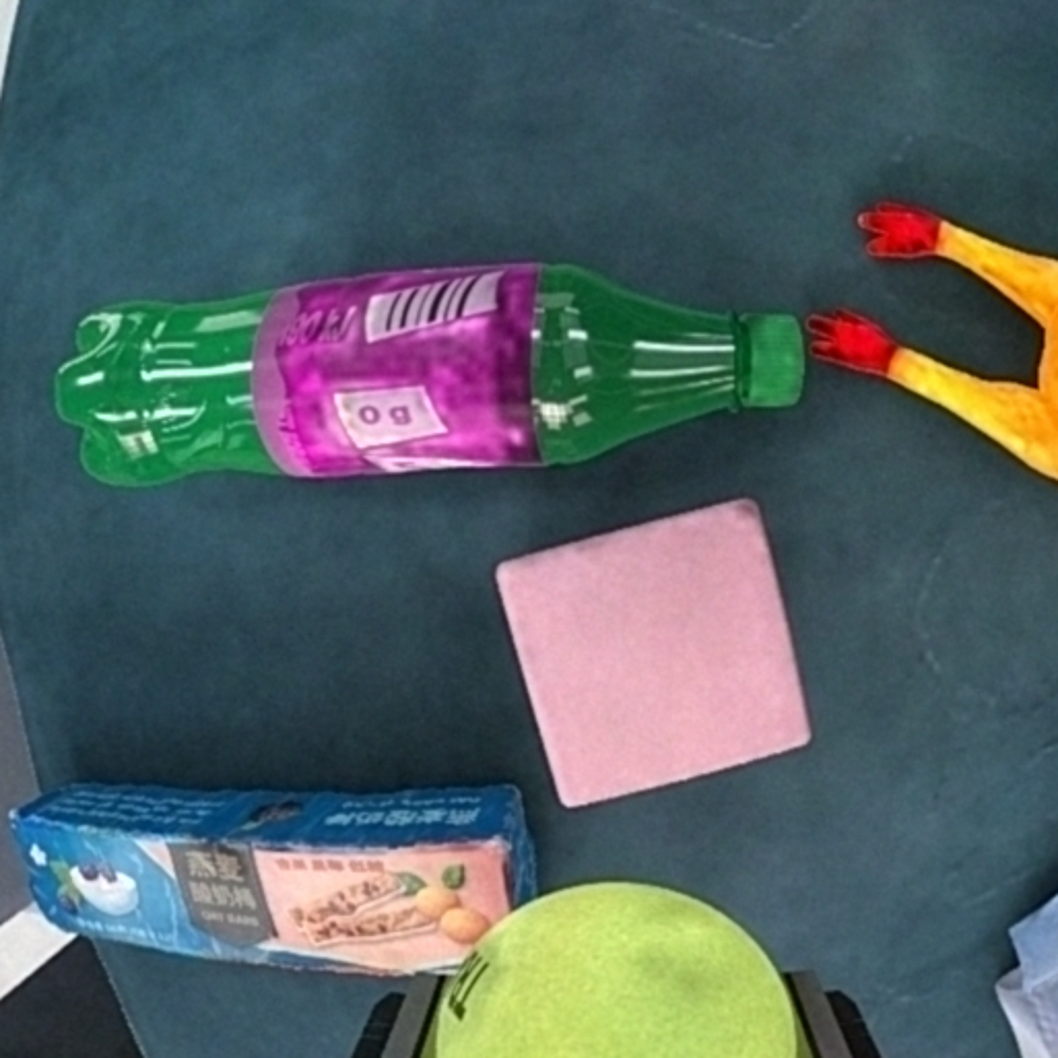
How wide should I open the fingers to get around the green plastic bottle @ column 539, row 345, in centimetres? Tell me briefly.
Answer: About 5.8 cm across.
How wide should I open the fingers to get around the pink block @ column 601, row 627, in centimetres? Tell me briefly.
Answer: About 6.8 cm across.
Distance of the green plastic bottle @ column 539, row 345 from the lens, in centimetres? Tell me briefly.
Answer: It's 19.5 cm away.
